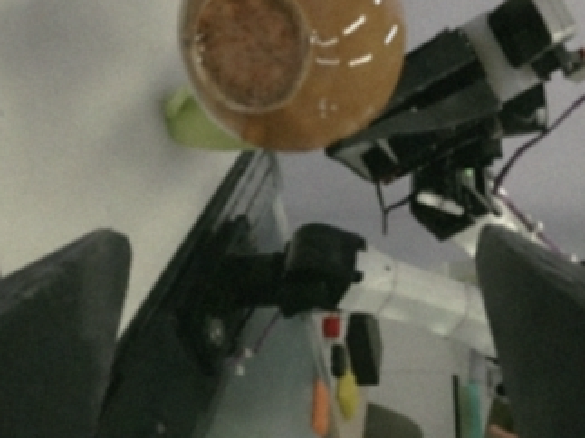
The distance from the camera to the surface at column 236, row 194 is 80.8 centimeters.
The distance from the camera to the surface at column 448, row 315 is 64.5 centimeters.
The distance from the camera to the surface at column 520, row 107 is 45.7 centimeters.
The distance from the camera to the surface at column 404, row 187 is 94.2 centimeters.
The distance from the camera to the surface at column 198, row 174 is 69.7 centimeters.
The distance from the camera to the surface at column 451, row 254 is 99.0 centimeters.
